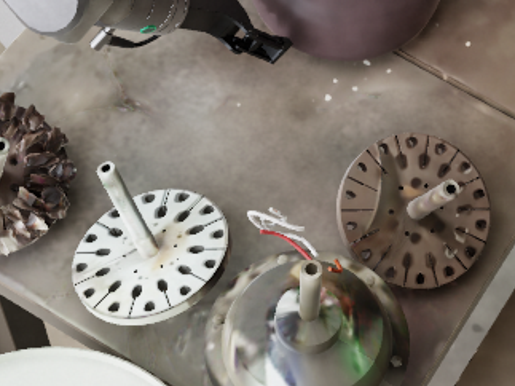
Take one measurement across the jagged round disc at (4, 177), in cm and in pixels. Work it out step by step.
Actual size ≈ 14.0 cm
Opposite edges: (4, 92), (4, 253)
Size in pixels = 253 - 92 = 161 px
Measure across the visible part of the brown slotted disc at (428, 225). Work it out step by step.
Actual size ≈ 13.7 cm
Opposite edges: (358, 156), (470, 267)
Size in pixels = √((470 - 358)² + (267 - 156)²) = 158 px
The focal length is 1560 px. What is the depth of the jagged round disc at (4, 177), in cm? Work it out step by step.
Depth = focal length × actual size / size in pixels = 1560 × 14.0 / 161 = 135.7 cm
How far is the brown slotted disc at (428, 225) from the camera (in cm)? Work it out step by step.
Depth = focal length × actual size / size in pixels = 1560 × 13.7 / 158 = 135.3 cm
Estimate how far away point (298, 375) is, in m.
1.217
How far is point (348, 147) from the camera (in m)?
1.429
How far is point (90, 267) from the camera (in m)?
1.318
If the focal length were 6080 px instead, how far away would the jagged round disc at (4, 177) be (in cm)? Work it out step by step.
Depth = focal length × actual size / size in pixels = 6080 × 14.0 / 161 = 528.7 cm
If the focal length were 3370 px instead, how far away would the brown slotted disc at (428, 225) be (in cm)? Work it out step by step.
Depth = focal length × actual size / size in pixels = 3370 × 13.7 / 158 = 292.2 cm
